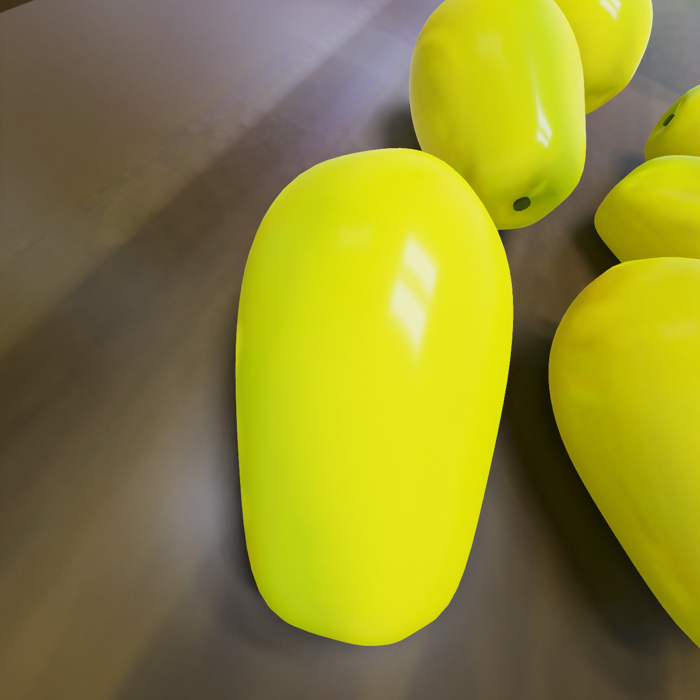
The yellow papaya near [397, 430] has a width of 5.2 centimetres.
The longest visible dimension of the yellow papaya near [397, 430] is 8.8 centimetres.
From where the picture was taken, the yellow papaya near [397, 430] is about 5.6 centimetres away.
